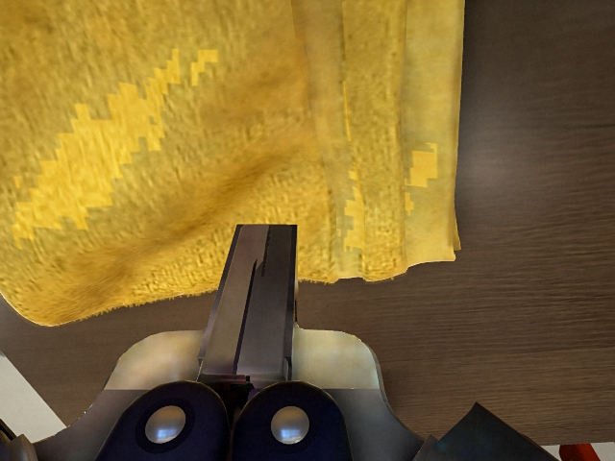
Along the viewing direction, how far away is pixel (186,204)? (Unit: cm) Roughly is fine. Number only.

12

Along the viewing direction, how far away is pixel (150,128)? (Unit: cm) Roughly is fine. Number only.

11

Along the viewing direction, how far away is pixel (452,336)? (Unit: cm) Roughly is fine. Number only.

19

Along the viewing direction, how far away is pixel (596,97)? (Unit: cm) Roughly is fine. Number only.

13

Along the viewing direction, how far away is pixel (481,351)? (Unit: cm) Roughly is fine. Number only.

20

